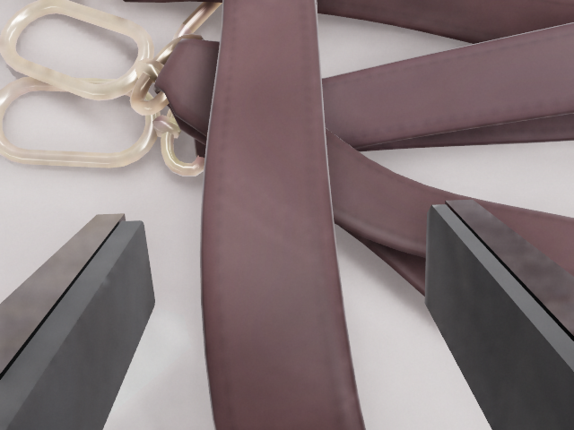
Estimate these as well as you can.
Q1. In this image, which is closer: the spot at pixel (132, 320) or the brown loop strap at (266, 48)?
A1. Going with the spot at pixel (132, 320).

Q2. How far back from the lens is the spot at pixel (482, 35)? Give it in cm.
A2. About 14.0 cm.

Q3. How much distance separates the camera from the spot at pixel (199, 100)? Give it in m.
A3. Estimated at 0.110 m.

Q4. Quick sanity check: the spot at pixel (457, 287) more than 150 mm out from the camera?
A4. No.

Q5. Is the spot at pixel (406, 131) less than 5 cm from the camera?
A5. No.

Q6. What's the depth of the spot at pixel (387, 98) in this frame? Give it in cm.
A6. Close to 12.4 cm.

